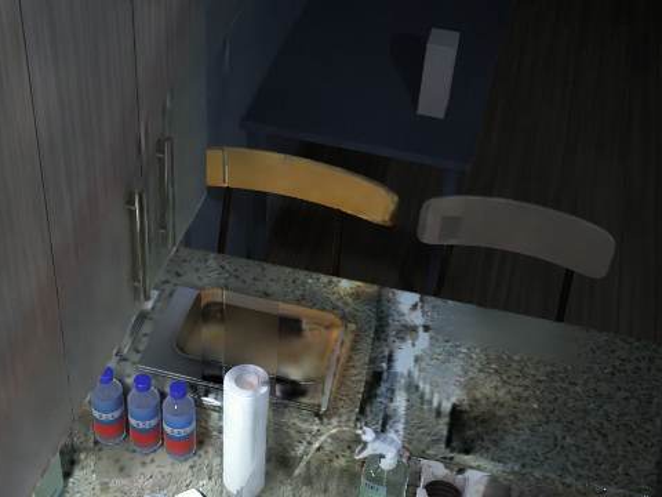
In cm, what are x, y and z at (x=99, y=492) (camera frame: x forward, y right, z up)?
(193.8, -42.0, -44.3)

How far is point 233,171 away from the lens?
96.59 inches

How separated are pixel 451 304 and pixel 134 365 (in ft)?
2.16

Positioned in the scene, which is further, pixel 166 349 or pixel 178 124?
pixel 166 349

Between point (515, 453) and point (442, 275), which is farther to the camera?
point (442, 275)

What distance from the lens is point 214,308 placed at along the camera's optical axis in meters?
2.12

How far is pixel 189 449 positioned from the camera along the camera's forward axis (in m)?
1.99

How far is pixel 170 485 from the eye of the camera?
77.22 inches

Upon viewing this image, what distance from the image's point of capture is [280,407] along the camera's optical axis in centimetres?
196.8

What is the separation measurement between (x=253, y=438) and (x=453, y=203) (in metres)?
0.77

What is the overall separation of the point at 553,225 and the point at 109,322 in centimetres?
125.2

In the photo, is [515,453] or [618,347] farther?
[618,347]

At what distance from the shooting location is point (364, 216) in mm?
2422

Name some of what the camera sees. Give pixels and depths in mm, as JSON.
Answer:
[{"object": "white paper towel roll", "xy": [239, 416], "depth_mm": 1802}, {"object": "tray", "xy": [265, 322], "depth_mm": 2104}, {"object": "seat", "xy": [550, 245], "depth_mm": 2375}, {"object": "cupboard door", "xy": [84, 138], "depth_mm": 1154}]

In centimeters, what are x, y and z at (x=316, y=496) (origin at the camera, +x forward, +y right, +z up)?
(196.7, -2.7, -45.5)

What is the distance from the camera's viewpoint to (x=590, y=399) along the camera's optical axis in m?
2.04

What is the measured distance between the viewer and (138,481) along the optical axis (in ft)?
6.44

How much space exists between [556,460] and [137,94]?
41.80 inches
